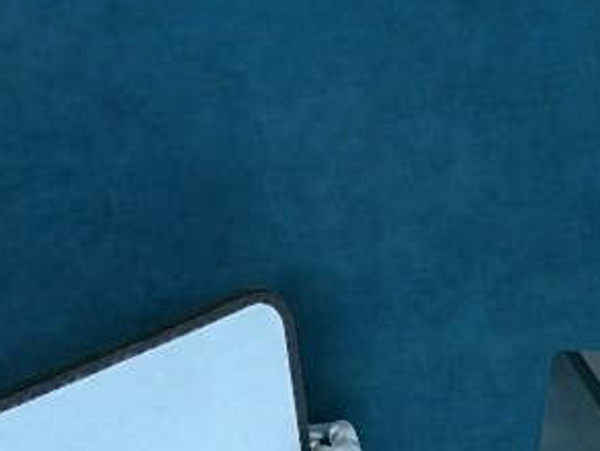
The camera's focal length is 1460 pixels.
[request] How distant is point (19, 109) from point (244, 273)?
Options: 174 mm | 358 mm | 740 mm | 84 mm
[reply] 84 mm
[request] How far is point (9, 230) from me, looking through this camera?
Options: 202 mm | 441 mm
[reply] 441 mm
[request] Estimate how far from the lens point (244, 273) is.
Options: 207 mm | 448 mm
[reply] 448 mm
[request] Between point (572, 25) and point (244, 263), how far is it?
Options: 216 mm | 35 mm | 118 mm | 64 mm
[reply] 118 mm
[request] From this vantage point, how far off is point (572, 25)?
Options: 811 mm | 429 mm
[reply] 429 mm
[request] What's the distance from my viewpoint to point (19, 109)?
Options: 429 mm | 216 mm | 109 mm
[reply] 429 mm
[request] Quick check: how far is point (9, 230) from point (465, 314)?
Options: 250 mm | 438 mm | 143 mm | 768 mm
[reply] 143 mm
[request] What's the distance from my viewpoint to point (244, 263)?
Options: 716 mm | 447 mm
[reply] 447 mm
